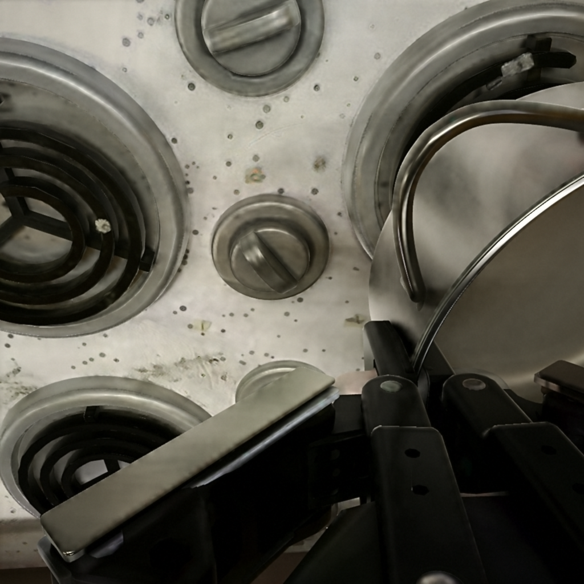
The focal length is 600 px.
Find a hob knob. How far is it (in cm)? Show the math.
Pixel: (268, 254)
Edge pixels: (229, 253), (309, 260)
Apparent span = √((309 - 229)² + (260 - 253)²) = 80 px
Real span ≈ 3.5 cm
Distance from the camera = focal length × real span / apparent span = 600 × 3.5 / 80 = 26.2 cm
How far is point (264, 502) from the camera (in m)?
0.108
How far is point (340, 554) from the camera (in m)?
0.084
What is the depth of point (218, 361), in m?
0.312
